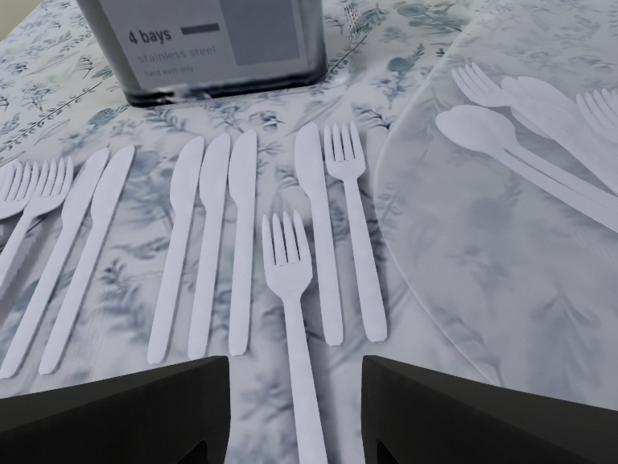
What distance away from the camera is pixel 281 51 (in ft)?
0.93

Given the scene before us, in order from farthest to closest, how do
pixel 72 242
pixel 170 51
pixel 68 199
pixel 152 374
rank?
1. pixel 170 51
2. pixel 68 199
3. pixel 72 242
4. pixel 152 374

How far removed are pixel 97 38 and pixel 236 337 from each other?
251 millimetres

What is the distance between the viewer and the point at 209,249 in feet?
0.69

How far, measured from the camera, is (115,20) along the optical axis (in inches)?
10.23

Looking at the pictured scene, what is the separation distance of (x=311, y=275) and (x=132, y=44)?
0.745ft

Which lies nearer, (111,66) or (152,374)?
(152,374)

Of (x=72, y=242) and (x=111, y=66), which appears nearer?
(x=72, y=242)

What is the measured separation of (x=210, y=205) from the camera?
0.23m

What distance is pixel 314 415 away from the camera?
14.5 cm

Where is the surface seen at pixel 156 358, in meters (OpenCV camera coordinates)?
(-0.072, 0.060, 0.173)

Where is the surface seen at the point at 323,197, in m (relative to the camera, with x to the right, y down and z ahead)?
(0.009, -0.021, 0.225)

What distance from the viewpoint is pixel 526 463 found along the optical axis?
0.061ft

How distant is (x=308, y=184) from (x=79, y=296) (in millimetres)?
146

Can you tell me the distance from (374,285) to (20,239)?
21.2 cm

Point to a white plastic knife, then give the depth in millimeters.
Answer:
[311, 139], 261 millimeters

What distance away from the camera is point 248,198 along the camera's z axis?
0.23 metres

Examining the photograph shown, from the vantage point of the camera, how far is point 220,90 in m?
0.31

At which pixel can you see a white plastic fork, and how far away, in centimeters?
(286,286), 18.6 centimeters
